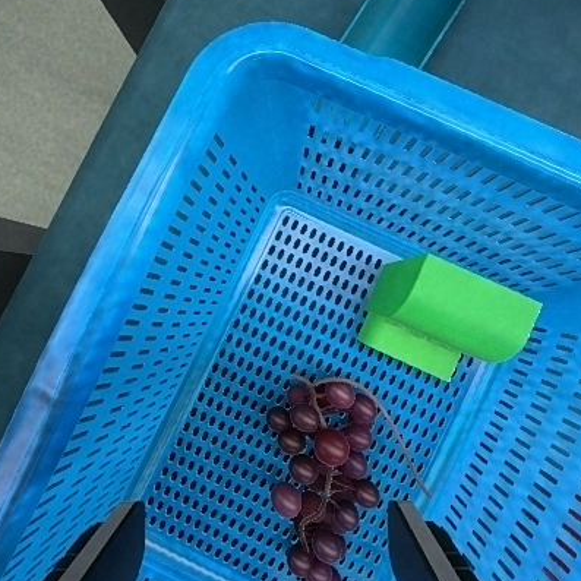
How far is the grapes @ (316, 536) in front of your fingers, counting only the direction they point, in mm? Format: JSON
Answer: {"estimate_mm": 82}
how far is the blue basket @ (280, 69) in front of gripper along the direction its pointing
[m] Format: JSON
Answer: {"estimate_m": 0.014}
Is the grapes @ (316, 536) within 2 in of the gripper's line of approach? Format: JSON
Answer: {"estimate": false}
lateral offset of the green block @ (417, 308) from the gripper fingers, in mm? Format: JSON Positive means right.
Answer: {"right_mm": 74}
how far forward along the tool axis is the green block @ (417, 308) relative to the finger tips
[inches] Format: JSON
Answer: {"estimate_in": 1.7}
